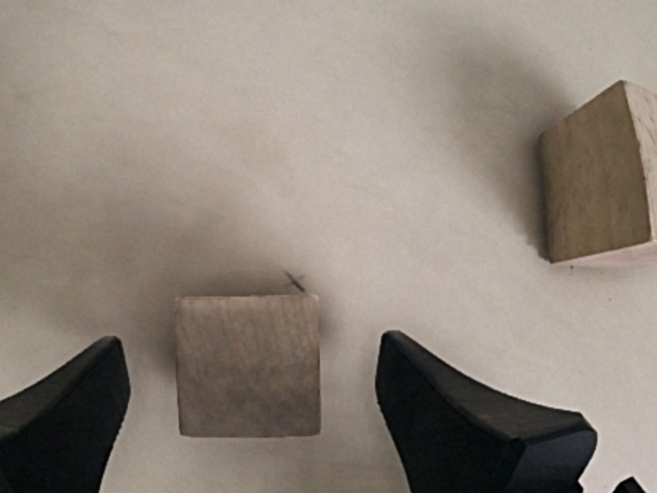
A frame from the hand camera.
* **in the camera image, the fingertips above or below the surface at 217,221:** Below
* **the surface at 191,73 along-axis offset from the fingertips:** 73 mm
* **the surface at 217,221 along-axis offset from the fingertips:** 42 mm
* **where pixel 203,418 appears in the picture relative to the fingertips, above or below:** Below
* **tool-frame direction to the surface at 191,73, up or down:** Up
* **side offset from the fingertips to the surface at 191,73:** Left by 25 mm
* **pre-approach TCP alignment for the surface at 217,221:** Left by 13 mm / up by 33 mm
